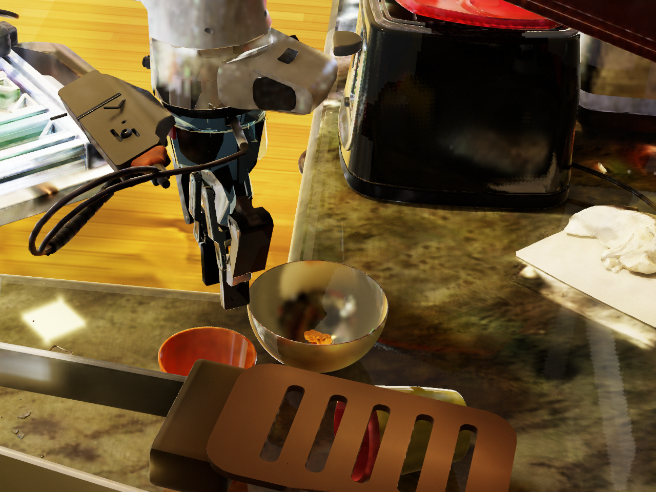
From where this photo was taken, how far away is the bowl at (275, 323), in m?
About 1.16m
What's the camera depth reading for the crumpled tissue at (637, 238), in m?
About 1.30m
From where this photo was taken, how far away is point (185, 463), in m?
About 0.48m
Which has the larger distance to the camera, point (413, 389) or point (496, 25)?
Point (496, 25)
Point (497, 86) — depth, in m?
About 1.31m
